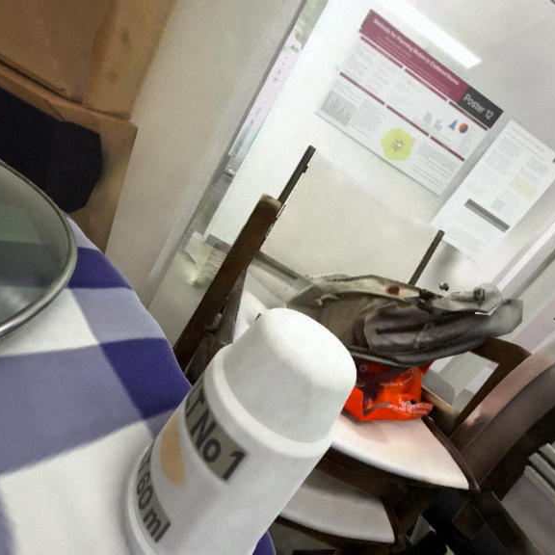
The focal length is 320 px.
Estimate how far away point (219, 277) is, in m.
0.47
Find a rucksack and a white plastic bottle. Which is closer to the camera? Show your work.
Rucksack: pixel (347, 304), depth ~ 63.8 cm
White plastic bottle: pixel (245, 418), depth ~ 7.0 cm
Comparison: 7.0 < 63.8
Closer to the camera: white plastic bottle
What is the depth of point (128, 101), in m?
0.71
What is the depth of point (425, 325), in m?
0.60
